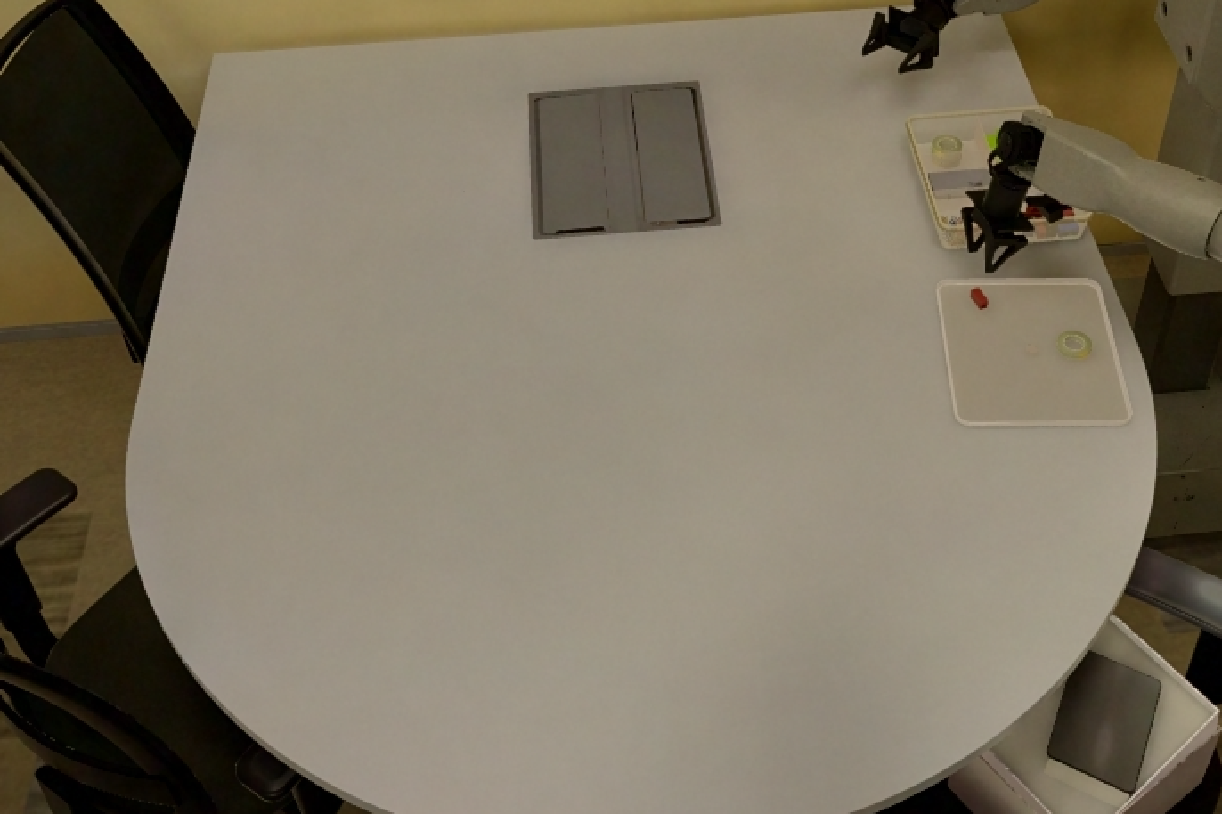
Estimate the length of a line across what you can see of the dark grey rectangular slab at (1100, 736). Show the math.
Actual size ≈ 15.5 cm
Endpoints: (1089, 776), (1121, 664)
Size in the image = √((1121 − 1089)² + (776 − 664)²) = 116 px
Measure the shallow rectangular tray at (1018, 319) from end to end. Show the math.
Actual size ≈ 25.9 cm
Endpoints: (944, 351), (1116, 351)
Size in the image = 1116 − 944 = 172 px
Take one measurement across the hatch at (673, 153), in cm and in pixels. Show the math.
Actual size ≈ 10.6 cm
Endpoints: (639, 158), (699, 151)
Size in the image = √((699 − 639)² + (158 − 151)²) = 60 px
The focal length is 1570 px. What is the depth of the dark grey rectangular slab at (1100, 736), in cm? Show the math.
Depth = focal length × actual size ÷ size in the image = 1570 × 15.5 ÷ 116 = 209.8 cm
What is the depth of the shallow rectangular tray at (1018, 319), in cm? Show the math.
Depth = focal length × actual size ÷ size in the image = 1570 × 25.9 ÷ 172 = 236.4 cm
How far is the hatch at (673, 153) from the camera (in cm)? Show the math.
Depth = focal length × actual size ÷ size in the image = 1570 × 10.6 ÷ 60 = 277.4 cm
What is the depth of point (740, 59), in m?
2.926
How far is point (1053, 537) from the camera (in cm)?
211.8
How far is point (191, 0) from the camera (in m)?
2.896
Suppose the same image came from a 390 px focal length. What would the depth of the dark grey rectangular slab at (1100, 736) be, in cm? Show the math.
Depth = focal length × actual size ÷ size in the image = 390 × 15.5 ÷ 116 = 52.1 cm
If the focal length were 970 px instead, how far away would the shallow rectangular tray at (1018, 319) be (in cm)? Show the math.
Depth = focal length × actual size ÷ size in the image = 970 × 25.9 ÷ 172 = 146.1 cm
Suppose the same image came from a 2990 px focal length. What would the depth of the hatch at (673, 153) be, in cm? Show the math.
Depth = focal length × actual size ÷ size in the image = 2990 × 10.6 ÷ 60 = 528.2 cm
